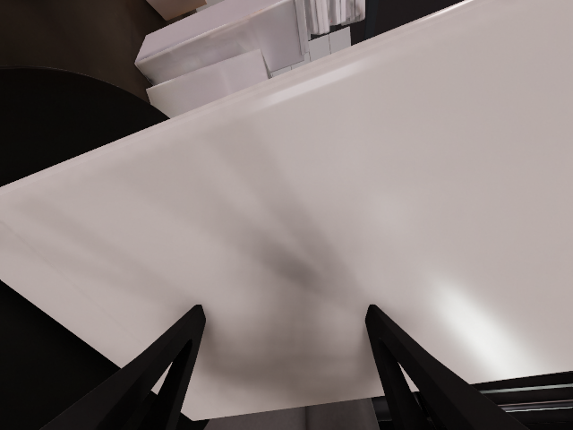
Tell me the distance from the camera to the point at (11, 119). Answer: 11.4 centimetres
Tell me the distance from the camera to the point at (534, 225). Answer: 7.8 centimetres
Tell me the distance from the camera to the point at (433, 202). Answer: 7.3 centimetres
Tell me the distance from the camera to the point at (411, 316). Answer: 10.4 centimetres
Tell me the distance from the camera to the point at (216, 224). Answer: 7.8 centimetres
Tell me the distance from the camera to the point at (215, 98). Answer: 93.4 centimetres
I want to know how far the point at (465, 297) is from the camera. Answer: 9.7 centimetres
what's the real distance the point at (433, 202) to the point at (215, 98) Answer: 111.9 centimetres
